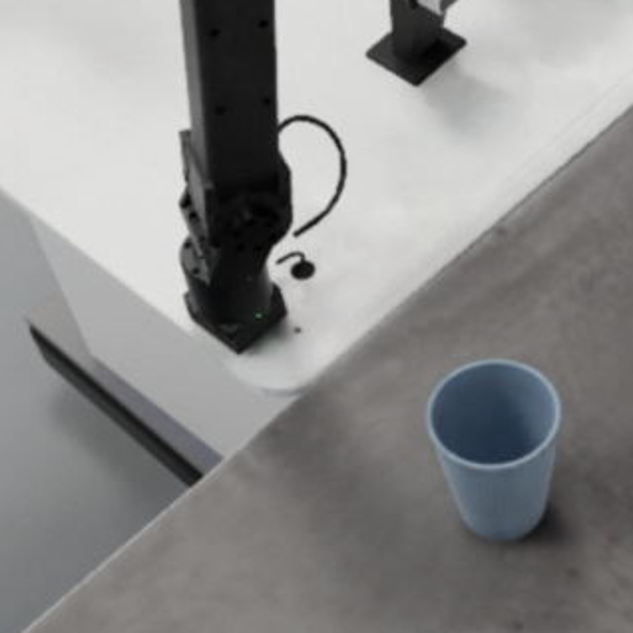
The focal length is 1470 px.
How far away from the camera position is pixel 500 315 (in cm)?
109.7

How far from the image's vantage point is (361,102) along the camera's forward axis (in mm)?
1252

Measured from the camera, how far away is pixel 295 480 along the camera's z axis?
3.384ft

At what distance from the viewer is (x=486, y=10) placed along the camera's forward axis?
1.302 meters

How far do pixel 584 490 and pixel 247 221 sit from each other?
291 millimetres

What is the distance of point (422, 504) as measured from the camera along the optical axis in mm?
1002

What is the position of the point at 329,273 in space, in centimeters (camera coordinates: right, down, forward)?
(1.0, -3.2, 114.0)

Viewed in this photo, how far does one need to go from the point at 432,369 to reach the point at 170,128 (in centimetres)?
34.0

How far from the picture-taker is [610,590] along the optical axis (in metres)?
0.938

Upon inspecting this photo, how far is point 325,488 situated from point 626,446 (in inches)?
8.30

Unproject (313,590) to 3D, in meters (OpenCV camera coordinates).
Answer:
(-0.002, 0.182, 0.973)

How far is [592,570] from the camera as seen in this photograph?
3.115 ft

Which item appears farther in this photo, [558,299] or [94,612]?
[558,299]

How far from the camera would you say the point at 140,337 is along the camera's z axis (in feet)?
5.562

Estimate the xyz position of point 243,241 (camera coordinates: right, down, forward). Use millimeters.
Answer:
(-49, -50, 1010)

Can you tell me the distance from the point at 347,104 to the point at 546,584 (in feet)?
1.577

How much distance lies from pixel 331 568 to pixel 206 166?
0.278 metres

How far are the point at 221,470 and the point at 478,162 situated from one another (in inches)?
13.30

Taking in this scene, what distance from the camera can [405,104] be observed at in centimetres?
124.4
